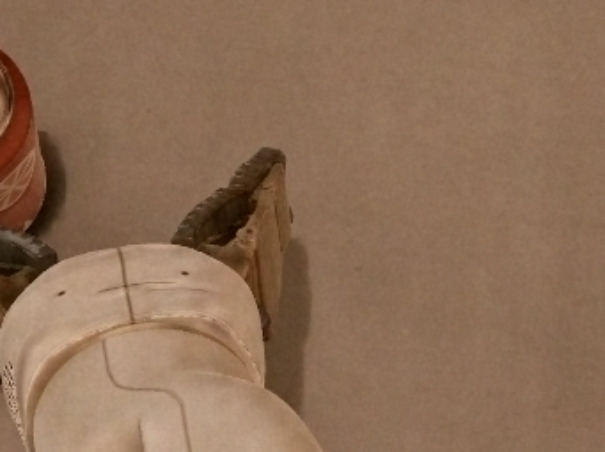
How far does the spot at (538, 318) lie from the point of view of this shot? Around 1.109 m
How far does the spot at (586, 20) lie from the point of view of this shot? Around 1.152 m
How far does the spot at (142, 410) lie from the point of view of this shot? Around 0.776 m
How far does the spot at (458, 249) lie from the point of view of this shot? Around 1.116 m
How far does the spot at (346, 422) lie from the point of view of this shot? Around 1.089 m
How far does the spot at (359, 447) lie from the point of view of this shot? Around 1.086 m
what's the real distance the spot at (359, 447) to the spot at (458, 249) Around 0.104 m
